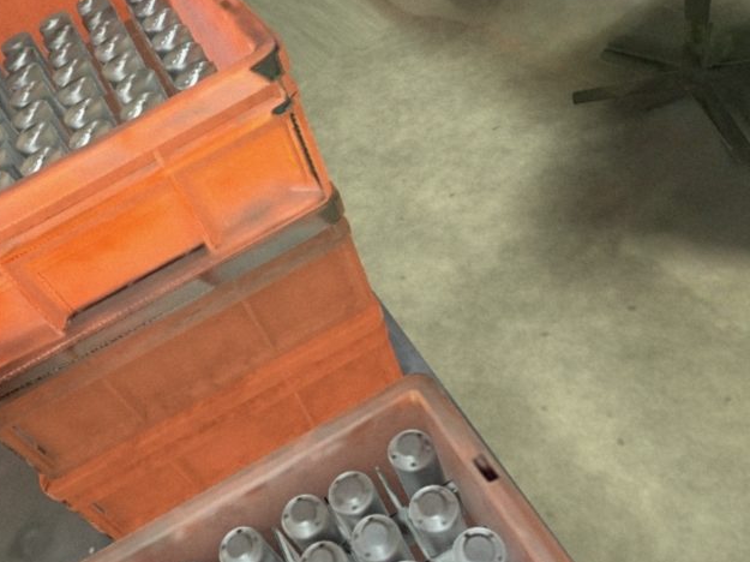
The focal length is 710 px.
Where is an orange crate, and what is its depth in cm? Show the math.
Position in the image: (138, 380)
Edges: (3, 444), (353, 241)
Span in the image = √((353 - 3)² + (444 - 241)²) = 405 px
Physical span ≈ 29.9 cm
Depth = focal length · physical span / span in the image = 710 · 29.9 / 405 = 52.4 cm
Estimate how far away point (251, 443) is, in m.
0.63
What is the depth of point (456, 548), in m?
0.46
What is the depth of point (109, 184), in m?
0.43
